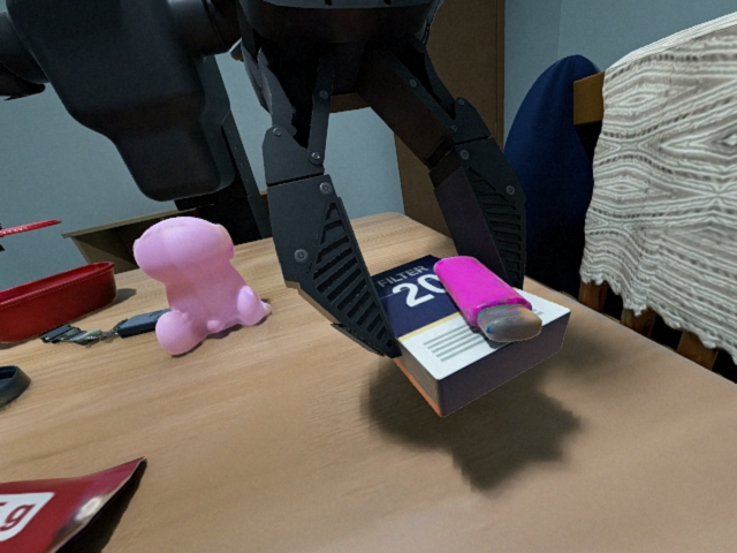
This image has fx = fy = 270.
distance the spot at (416,512) to the pink toy dog at (204,309) - 23.3 centimetres
viewer distance to the spot at (416,512) - 10.4 centimetres
the spot at (142,384) camera depth - 21.3 centimetres
